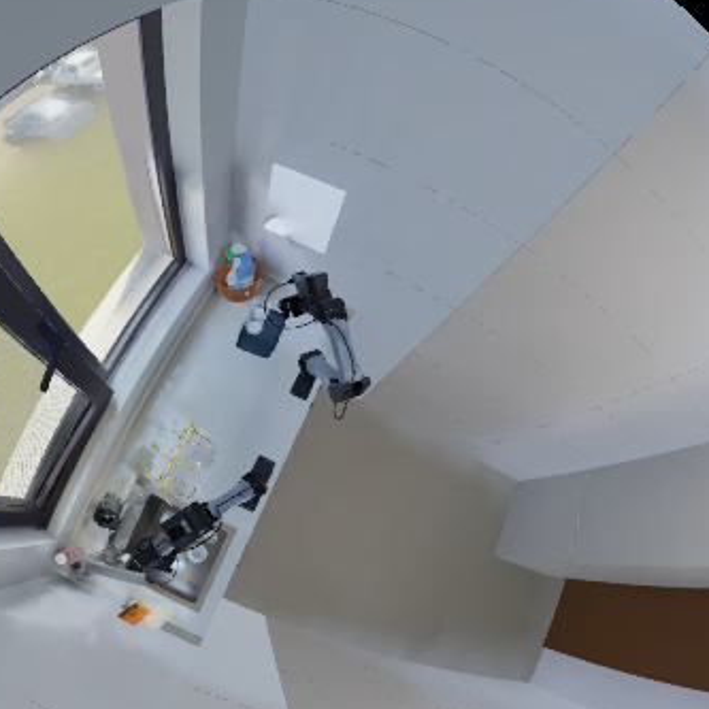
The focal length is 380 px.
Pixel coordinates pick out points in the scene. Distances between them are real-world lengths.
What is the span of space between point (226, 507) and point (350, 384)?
499 millimetres

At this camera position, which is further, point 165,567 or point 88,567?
point 165,567

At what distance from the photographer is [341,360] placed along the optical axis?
104.9 cm

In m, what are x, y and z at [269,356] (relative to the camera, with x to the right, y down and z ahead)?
(-0.329, 0.005, 1.436)

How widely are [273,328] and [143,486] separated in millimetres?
793

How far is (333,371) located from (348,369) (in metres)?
0.155

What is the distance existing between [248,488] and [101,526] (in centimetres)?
58.4

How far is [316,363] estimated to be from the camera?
4.165 ft

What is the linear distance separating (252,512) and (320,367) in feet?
1.816

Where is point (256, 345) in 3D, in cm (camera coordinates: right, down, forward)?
(-38.3, -3.8, 145.1)

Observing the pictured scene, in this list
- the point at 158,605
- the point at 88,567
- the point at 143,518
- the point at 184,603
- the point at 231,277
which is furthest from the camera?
the point at 231,277

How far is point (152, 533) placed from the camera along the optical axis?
4.034 ft

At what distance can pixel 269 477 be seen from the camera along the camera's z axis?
1.246m

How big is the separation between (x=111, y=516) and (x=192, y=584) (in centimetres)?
44.8

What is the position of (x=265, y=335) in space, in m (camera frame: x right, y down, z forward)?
(-0.355, -0.080, 1.479)

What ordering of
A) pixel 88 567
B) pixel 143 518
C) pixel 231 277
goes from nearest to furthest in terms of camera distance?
pixel 88 567
pixel 143 518
pixel 231 277

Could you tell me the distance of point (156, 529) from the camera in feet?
4.075

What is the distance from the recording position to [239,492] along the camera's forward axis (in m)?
1.021

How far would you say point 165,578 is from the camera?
1100 mm

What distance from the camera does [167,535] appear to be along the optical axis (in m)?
0.826

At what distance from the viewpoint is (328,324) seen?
1.033 metres

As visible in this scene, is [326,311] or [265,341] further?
[265,341]
